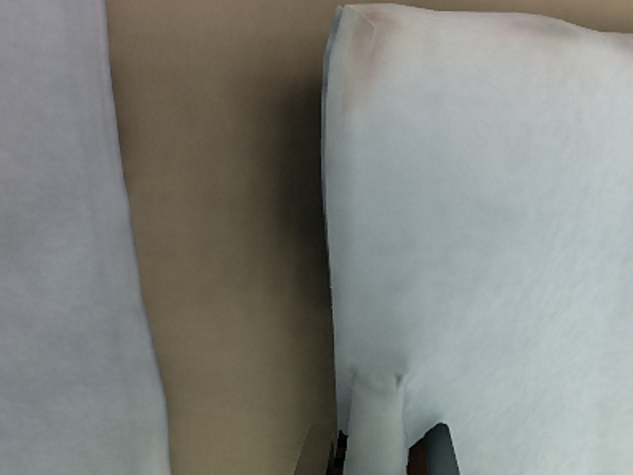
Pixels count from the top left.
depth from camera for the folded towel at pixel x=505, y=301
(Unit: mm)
83 mm.
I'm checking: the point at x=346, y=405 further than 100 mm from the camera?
No.
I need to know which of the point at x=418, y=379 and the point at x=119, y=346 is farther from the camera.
The point at x=119, y=346.
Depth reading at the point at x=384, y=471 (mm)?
70 mm.
